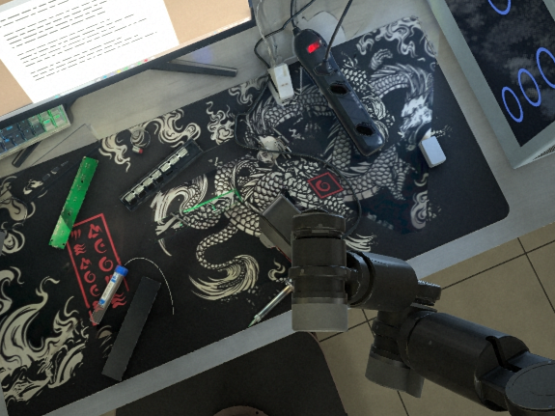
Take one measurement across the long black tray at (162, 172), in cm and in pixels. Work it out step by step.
Real span ≈ 16.4 cm
Edges: (124, 205), (197, 144)
Span in the image = √((197 - 124)² + (205 - 144)²) = 95 px
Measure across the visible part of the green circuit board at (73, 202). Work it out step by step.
Real span ≈ 16.1 cm
Edges: (55, 247), (91, 158)
Span in the image = √((91 - 55)² + (247 - 158)²) = 96 px
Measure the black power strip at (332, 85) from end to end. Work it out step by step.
Real span ≈ 26.5 cm
Edges: (298, 27), (373, 152)
Span in the image = √((373 - 298)² + (152 - 27)²) = 146 px
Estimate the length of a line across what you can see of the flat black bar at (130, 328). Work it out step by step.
Real span ≈ 16.7 cm
Edges: (111, 377), (151, 279)
Span in the image = √((151 - 111)² + (377 - 279)²) = 106 px
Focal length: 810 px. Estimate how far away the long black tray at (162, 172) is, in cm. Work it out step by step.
Depth = focal length × real span / span in the image = 810 × 16.4 / 95 = 139.8 cm
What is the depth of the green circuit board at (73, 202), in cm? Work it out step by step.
Depth = focal length × real span / span in the image = 810 × 16.1 / 96 = 135.8 cm
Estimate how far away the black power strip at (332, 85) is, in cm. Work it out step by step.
Depth = focal length × real span / span in the image = 810 × 26.5 / 146 = 147.0 cm
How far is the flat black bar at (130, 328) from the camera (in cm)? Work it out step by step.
Depth = focal length × real span / span in the image = 810 × 16.7 / 106 = 127.6 cm
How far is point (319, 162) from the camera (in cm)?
141.3
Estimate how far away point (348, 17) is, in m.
1.494
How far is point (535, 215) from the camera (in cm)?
138.1
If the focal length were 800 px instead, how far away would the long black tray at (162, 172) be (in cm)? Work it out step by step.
Depth = focal length × real span / span in the image = 800 × 16.4 / 95 = 138.1 cm
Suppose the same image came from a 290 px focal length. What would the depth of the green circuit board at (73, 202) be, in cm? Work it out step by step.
Depth = focal length × real span / span in the image = 290 × 16.1 / 96 = 48.6 cm
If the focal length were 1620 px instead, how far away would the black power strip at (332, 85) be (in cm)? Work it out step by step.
Depth = focal length × real span / span in the image = 1620 × 26.5 / 146 = 294.0 cm
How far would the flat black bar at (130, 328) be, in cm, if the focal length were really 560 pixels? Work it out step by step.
Depth = focal length × real span / span in the image = 560 × 16.7 / 106 = 88.2 cm
